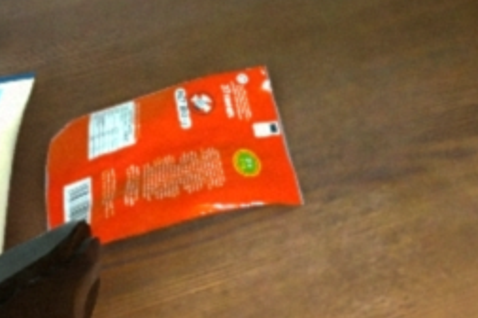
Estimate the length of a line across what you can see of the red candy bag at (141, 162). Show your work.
Actual size ≈ 15.8 cm
Endpoints: (45, 181), (283, 134)
Size in the image = √((283 − 45)² + (181 − 134)²) = 243 px
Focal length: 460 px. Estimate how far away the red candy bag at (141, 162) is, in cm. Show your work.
Distance from the camera = focal length × actual size ÷ size in the image = 460 × 15.8 ÷ 243 = 29.9 cm
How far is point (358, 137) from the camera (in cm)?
32.7
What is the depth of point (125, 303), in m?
0.269
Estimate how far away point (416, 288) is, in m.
0.262
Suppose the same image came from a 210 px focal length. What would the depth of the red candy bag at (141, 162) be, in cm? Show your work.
Distance from the camera = focal length × actual size ÷ size in the image = 210 × 15.8 ÷ 243 = 13.7 cm
